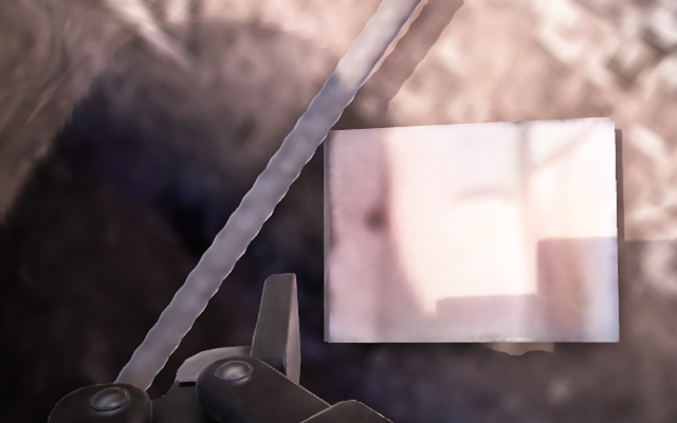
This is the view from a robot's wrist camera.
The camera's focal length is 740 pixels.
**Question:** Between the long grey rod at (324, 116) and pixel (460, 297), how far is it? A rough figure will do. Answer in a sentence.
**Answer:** From pixel (460, 297) to the long grey rod at (324, 116) it is 6 cm.

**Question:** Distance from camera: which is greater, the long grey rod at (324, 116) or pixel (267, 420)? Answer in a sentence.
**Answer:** Measured from the camera, the farther of the long grey rod at (324, 116) and pixel (267, 420) is the long grey rod at (324, 116).

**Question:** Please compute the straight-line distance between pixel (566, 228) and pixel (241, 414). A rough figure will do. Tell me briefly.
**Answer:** Between pixel (566, 228) and pixel (241, 414), the distance is 11 cm.

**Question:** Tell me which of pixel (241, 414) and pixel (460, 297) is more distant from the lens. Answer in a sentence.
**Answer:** Comparing how far pixel (241, 414) and pixel (460, 297) are from the camera, the farther is pixel (460, 297).

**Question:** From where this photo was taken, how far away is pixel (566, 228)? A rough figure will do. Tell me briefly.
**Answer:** Along the camera's viewing axis, pixel (566, 228) is 18 cm out.

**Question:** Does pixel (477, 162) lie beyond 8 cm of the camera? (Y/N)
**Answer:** Y

